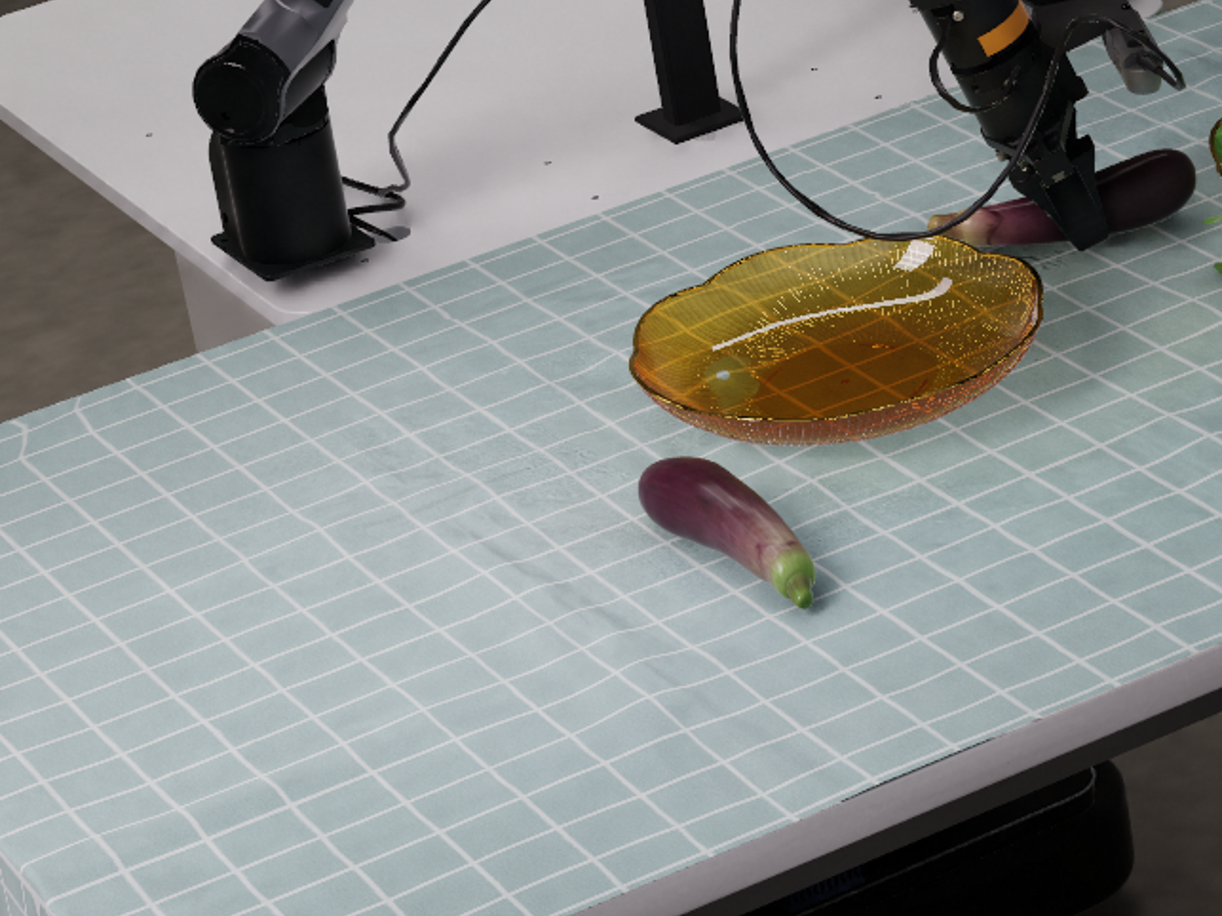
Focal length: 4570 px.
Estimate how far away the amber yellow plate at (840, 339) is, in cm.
269.3
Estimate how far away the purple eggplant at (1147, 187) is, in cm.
276.8
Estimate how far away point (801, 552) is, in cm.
246.6
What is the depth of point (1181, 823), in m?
3.635
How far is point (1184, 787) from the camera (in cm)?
368.3
